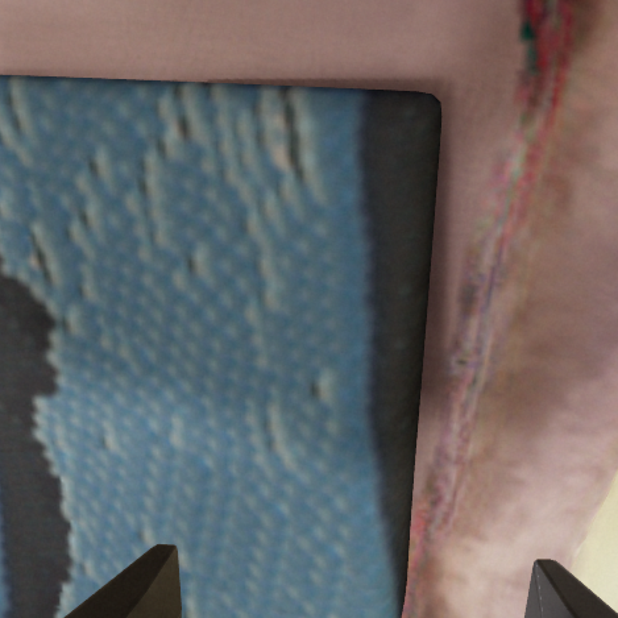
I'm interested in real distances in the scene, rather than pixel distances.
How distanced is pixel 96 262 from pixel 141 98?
3.6 cm

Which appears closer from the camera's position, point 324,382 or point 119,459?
point 324,382

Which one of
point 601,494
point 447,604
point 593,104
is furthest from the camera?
point 447,604

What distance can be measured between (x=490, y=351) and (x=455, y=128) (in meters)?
0.046

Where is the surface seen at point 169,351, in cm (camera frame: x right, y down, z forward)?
(-2.9, 0.9, 17.2)

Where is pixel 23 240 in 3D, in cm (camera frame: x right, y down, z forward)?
(-6.2, -1.5, 17.8)

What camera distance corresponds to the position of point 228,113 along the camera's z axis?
6.06 inches

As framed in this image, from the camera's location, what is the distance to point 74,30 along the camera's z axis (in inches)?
6.32

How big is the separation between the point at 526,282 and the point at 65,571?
13.3cm

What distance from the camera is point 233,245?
0.160 m

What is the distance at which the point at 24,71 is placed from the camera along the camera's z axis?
16.7cm

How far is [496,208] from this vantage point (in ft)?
0.500

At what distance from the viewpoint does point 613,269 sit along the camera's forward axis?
15.1 centimetres

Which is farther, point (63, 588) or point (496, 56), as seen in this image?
point (63, 588)

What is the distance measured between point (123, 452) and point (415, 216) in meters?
0.088

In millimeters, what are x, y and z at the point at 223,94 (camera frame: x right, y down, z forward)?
(-16, -40, 155)

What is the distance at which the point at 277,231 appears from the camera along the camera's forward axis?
6.15 inches

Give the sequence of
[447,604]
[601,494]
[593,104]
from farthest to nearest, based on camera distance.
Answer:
[447,604] > [601,494] > [593,104]

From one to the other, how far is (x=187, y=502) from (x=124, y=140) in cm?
7.9

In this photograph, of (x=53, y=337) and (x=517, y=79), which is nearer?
(x=517, y=79)

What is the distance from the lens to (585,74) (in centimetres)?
13.9

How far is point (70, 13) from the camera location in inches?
6.28

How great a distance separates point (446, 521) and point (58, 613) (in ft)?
0.333
